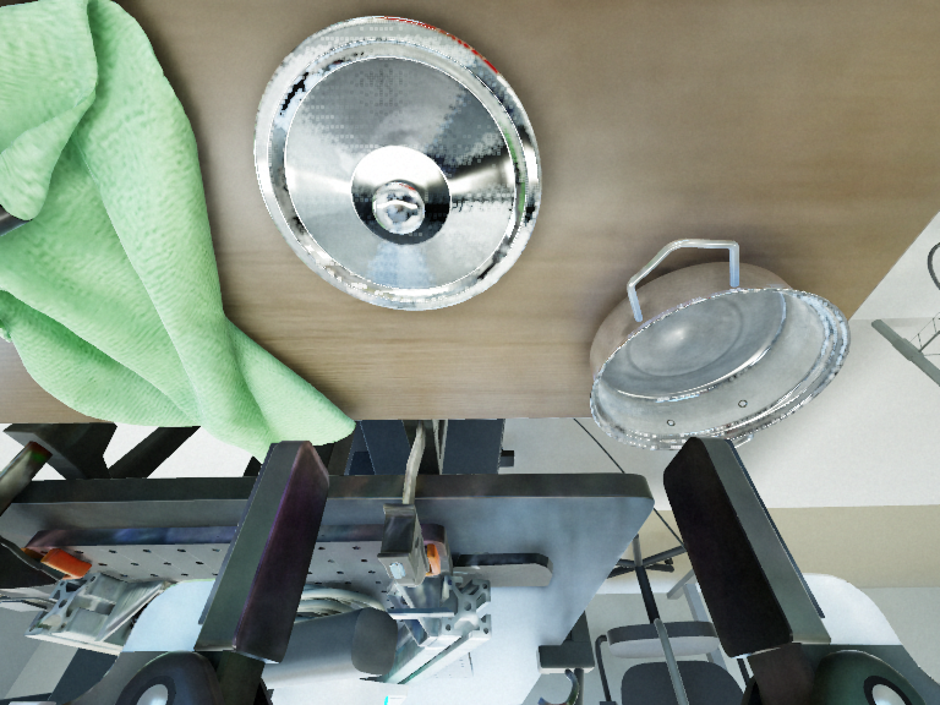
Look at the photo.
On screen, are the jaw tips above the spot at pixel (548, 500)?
yes
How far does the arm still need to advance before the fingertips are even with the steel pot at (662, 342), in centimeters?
7.5
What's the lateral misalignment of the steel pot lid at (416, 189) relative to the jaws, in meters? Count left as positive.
0.025
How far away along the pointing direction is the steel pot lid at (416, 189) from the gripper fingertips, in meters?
0.075
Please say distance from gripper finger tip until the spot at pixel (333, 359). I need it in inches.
4.9
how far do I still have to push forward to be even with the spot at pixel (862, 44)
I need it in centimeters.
8.0
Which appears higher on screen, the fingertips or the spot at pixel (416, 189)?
the spot at pixel (416, 189)
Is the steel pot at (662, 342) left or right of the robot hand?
right
